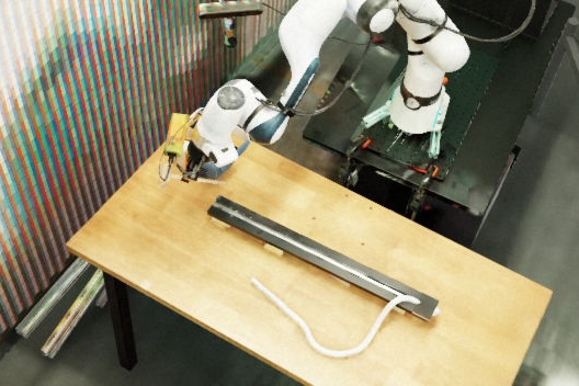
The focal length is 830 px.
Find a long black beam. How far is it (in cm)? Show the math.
Position in the image: (222, 208)
Opposite edges: (211, 206), (436, 314)
Size in the image = √((436 − 211)² + (314 − 206)²) = 250 px
Physical size ≈ 67.8 cm
Distance = focal length × physical size ÷ size in the image = 830 × 67.8 ÷ 250 = 225.1 cm
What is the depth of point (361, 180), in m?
3.176
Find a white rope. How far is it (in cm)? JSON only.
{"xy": [259, 285], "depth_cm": 220.5}
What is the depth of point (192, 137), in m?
2.090
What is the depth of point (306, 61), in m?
2.011
